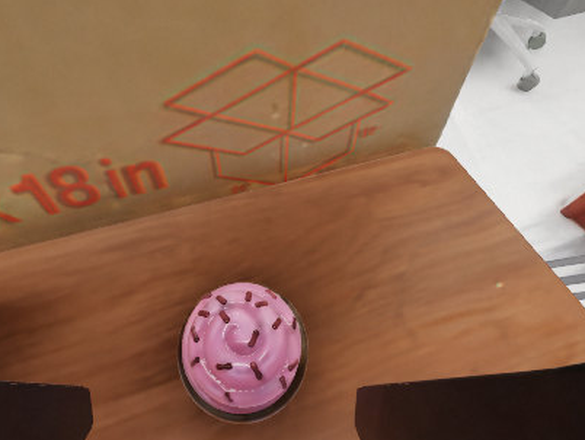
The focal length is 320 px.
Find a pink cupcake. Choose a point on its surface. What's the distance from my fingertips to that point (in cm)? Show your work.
Where the fingertips would meet: pixel (223, 403), depth ~ 8.5 cm
Pink cupcake: pixel (240, 351), depth ~ 10.1 cm
Forward = object depth - fingertip depth = 10.1 - 8.5 = 1.6 cm
Right of the fingertips ~ 0.4 cm
Down from the fingertips ~ -0.7 cm
Straight-line distance = sqrt(forward**2 + right**2 + down**2) = sqrt(1.6**2 + 0.4**2 + (-0.7)**2) = 1.8 cm
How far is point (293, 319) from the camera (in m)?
0.115
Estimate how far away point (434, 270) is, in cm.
16.8
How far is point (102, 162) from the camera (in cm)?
18.7
